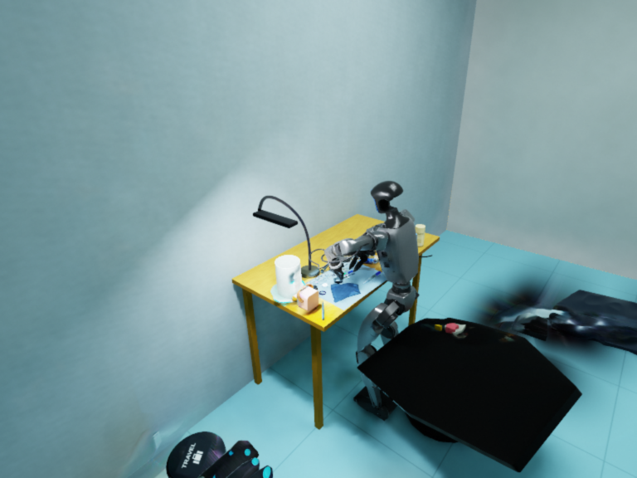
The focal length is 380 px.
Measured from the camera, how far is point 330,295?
1846 mm

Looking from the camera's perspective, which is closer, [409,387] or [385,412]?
[409,387]

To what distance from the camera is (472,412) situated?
1.59 metres

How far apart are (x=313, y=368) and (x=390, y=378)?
370 mm

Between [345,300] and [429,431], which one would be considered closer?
[345,300]

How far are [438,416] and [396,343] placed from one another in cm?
45.0

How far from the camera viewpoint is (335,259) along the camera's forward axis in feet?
5.80

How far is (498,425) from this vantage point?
1.53 m

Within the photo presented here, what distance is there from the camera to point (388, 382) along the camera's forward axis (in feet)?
5.74

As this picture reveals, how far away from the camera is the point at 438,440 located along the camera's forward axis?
6.476 ft

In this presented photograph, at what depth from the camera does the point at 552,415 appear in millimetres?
1575

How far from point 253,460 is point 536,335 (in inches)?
83.29

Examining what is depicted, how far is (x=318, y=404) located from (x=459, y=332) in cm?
82.7

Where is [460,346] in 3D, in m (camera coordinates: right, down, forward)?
(0.720, 0.544, 1.946)

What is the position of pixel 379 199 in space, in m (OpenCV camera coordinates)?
(0.272, -0.176, 1.719)

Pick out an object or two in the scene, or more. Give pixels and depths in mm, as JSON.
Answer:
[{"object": "large tapered container", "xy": [286, 266], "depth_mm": 1875}, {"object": "desk lamp", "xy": [274, 217], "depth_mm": 1444}, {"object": "dark navy cloth", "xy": [336, 290], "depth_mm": 1876}, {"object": "pink speaker box", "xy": [304, 298], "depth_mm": 1708}]

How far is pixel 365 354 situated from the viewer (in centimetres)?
200.7
